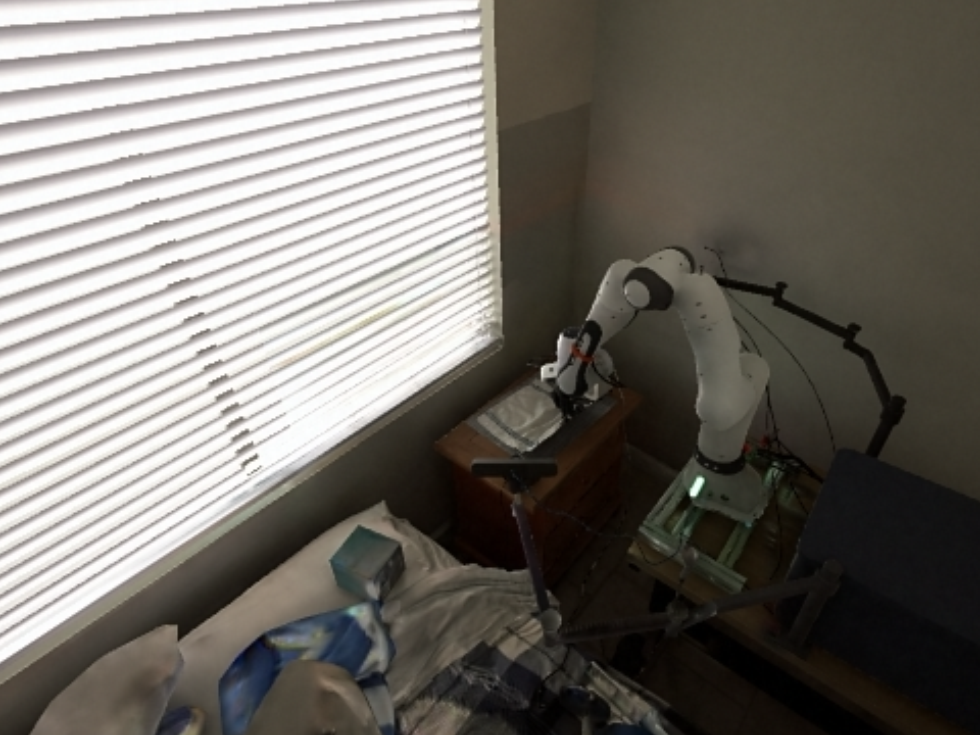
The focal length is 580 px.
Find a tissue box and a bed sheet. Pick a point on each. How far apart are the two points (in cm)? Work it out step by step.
Tissue box: at (360, 570), depth ≈ 135.3 cm
Bed sheet: at (417, 635), depth ≈ 133.4 cm
Gap in the image plane ≈ 20.0 cm
Depth gap = 135.3 − 133.4 = 1.9 cm
Total distance = √(gap in the image plane² + depth gap²) = √(20.0² + 1.9²) = 20.1 cm
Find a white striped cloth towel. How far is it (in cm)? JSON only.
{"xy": [525, 423], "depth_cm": 196.8}
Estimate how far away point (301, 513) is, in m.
1.66
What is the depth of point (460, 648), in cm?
130.2
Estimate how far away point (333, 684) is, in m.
1.03
